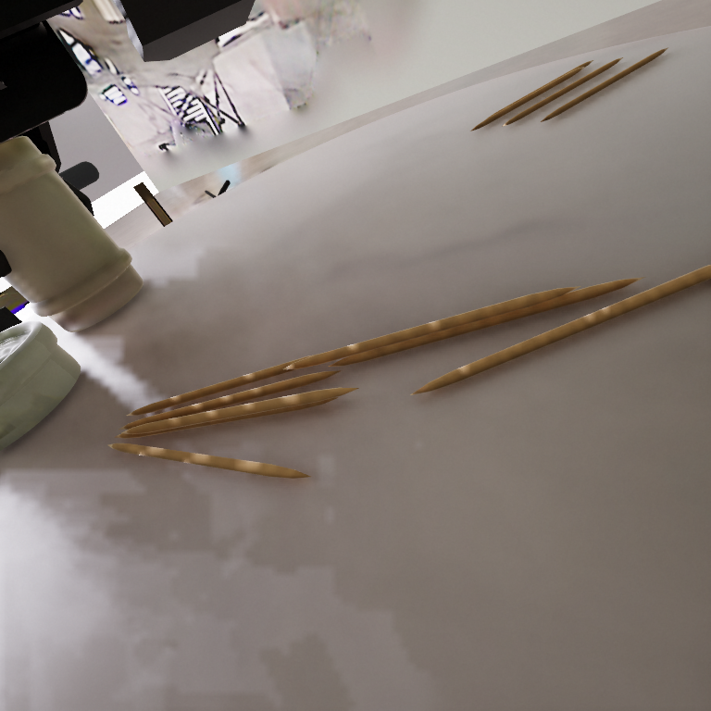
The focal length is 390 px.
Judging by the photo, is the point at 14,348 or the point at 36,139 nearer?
the point at 14,348

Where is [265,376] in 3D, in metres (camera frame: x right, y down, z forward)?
(-0.021, 0.005, 0.093)

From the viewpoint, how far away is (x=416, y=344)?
8.0 centimetres

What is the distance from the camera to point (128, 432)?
9.4cm

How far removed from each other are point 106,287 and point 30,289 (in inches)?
1.08

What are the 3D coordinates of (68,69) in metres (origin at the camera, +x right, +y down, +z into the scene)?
(-0.078, -0.078, 0.106)

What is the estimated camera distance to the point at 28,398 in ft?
0.398

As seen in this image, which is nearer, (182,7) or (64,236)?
(182,7)

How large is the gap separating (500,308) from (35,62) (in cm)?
13.5

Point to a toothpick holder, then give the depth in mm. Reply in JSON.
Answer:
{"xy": [51, 260], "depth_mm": 158}

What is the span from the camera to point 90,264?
167mm

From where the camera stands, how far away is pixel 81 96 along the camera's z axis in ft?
0.358

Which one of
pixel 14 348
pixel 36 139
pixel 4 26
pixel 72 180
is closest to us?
pixel 4 26

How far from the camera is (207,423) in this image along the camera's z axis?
3.45 inches

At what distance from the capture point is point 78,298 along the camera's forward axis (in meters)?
0.166

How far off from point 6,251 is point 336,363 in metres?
0.153

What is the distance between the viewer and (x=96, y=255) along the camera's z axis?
0.169 metres

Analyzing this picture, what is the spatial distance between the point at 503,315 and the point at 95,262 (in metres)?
0.172
